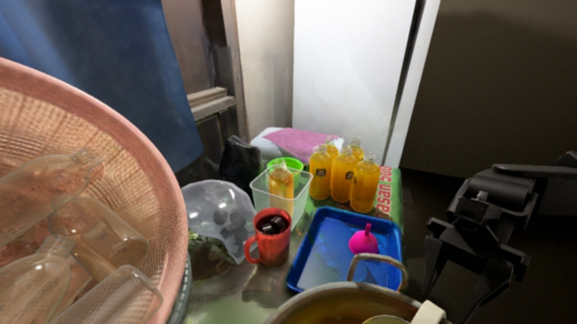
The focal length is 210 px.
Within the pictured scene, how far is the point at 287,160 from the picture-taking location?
700mm

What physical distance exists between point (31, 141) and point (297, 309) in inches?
15.99

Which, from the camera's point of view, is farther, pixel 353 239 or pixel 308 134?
pixel 308 134

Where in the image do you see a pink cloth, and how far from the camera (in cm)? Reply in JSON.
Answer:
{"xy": [306, 145], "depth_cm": 74.5}

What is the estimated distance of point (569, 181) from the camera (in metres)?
0.315

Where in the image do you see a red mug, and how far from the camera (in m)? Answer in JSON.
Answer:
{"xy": [279, 248], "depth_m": 0.404}

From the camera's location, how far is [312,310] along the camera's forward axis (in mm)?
266

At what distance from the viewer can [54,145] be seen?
0.291 meters

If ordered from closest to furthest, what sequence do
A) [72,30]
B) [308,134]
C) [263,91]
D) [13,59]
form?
[13,59] → [72,30] → [308,134] → [263,91]

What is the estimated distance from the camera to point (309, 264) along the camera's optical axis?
0.441 m

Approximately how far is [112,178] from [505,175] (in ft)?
1.984

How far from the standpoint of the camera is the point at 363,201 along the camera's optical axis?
55.0cm

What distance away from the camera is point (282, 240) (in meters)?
0.396

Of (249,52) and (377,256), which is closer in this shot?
(377,256)

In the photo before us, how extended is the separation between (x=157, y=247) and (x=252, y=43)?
0.823m

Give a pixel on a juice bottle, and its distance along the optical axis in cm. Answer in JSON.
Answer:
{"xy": [321, 157], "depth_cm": 56.5}

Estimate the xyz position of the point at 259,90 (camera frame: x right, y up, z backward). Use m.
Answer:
(-0.133, 0.330, -0.972)

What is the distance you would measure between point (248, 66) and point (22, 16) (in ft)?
2.089

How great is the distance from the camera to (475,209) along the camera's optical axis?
0.228m

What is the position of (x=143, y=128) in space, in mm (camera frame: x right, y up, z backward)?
(-308, 71, -447)
